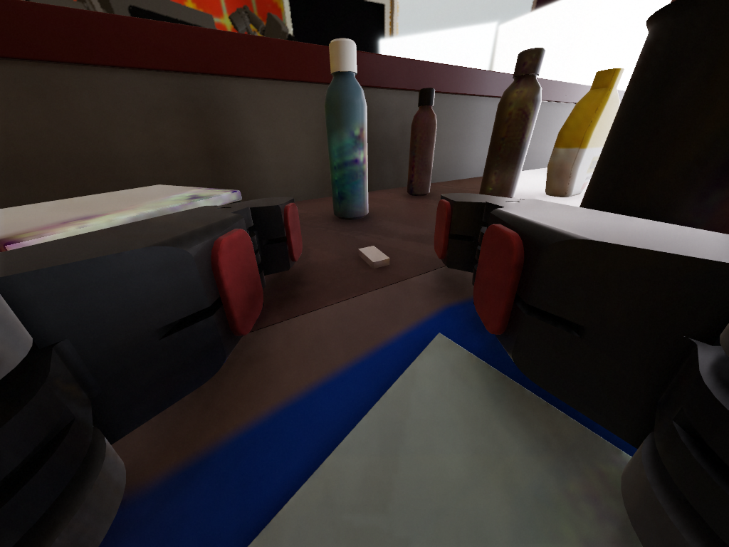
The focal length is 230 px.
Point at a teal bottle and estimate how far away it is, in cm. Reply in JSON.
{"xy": [339, 98], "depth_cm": 23.2}
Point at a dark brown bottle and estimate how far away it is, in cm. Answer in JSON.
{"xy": [518, 131], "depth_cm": 31.8}
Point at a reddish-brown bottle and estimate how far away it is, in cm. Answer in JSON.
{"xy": [420, 184], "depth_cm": 39.4}
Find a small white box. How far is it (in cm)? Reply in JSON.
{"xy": [377, 256], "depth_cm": 18.9}
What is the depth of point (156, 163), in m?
0.29
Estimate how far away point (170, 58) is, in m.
0.26
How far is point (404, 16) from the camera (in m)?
0.36
